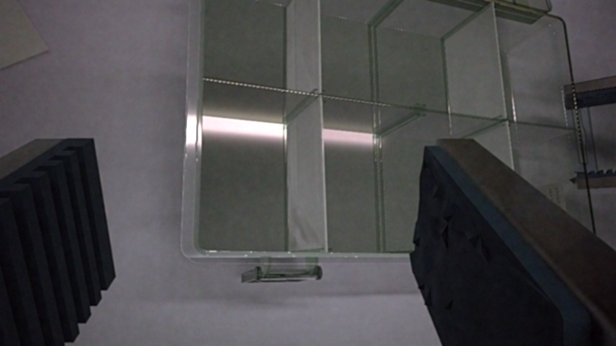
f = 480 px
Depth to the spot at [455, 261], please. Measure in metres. 0.056
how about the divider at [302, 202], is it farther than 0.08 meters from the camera Yes.
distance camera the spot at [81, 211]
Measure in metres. 0.067
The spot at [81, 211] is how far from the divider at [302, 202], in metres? 0.139
